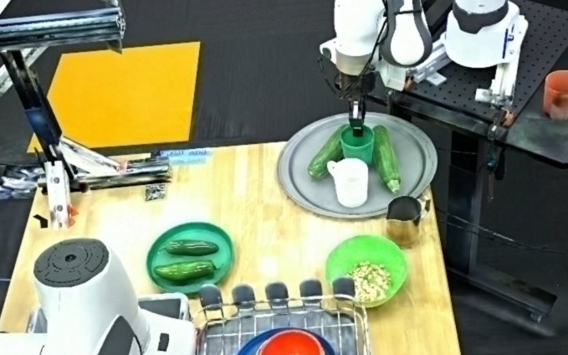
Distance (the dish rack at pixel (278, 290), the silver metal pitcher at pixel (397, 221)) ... 0.3 metres
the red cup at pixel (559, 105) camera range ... 1.8 metres
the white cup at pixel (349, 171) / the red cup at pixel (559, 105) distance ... 0.5 metres
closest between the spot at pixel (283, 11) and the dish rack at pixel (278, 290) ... the dish rack at pixel (278, 290)
